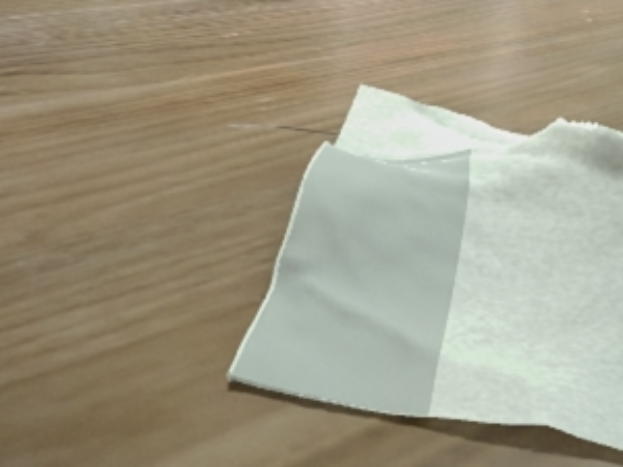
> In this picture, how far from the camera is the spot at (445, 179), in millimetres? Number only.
202
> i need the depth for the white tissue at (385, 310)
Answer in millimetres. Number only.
174
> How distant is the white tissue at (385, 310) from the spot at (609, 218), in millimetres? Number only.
65
